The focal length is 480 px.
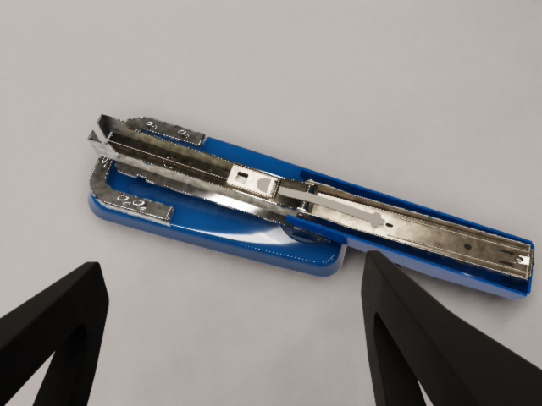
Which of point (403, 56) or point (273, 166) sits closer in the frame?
point (273, 166)

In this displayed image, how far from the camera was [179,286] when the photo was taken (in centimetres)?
23.4

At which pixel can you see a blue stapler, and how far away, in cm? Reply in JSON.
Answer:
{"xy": [288, 222], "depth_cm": 22.7}

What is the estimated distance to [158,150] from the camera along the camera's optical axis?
9.26 inches

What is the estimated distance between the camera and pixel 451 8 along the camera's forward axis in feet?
1.015

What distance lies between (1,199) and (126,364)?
0.112 metres

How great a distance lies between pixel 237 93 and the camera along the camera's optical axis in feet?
0.924

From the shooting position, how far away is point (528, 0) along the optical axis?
312 millimetres

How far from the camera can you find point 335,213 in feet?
0.731

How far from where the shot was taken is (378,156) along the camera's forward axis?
0.869 ft

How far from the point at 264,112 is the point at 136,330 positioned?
13.7 centimetres

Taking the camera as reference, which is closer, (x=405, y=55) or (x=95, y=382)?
(x=95, y=382)

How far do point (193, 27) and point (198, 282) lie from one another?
16.5 centimetres

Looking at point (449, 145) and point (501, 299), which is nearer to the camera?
point (501, 299)

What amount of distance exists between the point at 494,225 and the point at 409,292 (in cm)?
18.4

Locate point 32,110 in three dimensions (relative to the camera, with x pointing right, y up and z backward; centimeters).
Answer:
(-13.7, 5.3, -27.5)

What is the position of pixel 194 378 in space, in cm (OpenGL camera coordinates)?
(-3.5, -8.0, -21.7)

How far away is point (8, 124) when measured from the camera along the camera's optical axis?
271 mm
